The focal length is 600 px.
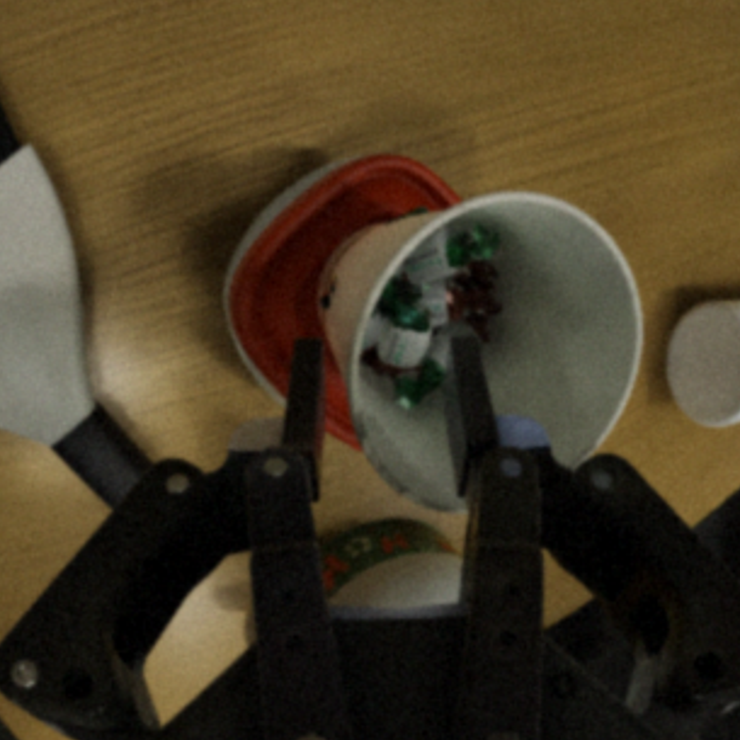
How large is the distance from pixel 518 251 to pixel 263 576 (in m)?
0.144

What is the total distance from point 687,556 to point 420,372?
13.7 cm

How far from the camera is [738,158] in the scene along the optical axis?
41.6 cm

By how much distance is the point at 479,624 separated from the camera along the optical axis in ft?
0.289

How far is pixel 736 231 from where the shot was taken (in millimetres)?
430

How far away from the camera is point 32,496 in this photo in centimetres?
29.7

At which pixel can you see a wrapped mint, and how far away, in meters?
(401, 333), 0.209 meters

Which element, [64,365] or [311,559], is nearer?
[311,559]

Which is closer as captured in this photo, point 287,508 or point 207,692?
point 207,692

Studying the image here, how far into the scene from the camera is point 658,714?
0.085m

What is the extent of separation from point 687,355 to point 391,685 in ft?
1.287

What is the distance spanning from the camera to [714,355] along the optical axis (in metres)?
0.375

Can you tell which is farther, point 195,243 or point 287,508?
point 195,243

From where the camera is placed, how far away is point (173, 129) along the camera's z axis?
27.6cm

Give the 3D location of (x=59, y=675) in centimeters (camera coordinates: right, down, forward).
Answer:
(-4.9, 5.3, 8.1)

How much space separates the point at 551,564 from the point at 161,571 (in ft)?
1.240

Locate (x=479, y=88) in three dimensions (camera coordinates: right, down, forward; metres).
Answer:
(0.067, -0.167, 0.325)

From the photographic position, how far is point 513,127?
0.338 metres
